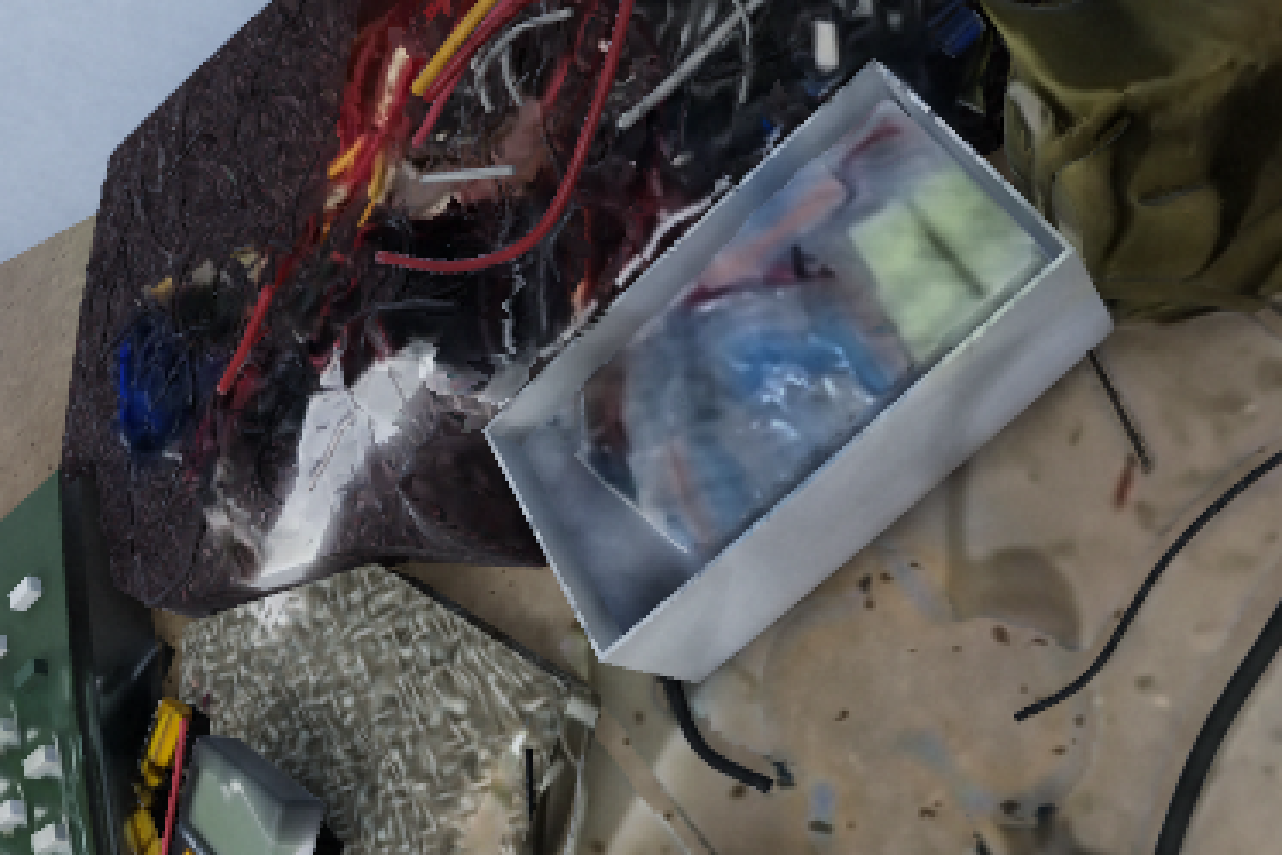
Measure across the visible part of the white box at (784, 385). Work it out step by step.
True span ≈ 19.0 cm
Edge pixels: (564, 587), (1007, 181)
Span in the image = √((1007 - 564)² + (587 - 181)²) = 601 px
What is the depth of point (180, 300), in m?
0.569
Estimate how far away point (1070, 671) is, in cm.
31.1
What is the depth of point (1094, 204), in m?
0.282
